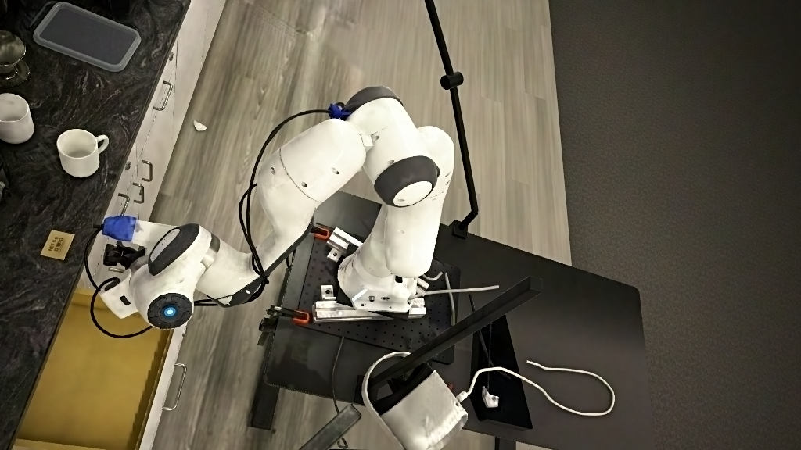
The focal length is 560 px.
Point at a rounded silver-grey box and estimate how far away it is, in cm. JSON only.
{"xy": [425, 399], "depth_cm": 119.9}
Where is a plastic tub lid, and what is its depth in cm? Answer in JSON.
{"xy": [76, 32], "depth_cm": 146.9}
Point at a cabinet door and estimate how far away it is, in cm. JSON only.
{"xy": [189, 69], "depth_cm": 212.5}
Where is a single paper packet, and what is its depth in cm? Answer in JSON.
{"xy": [58, 248], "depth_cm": 121.3}
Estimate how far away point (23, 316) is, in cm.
113.3
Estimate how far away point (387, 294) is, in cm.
144.4
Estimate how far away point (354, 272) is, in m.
1.415
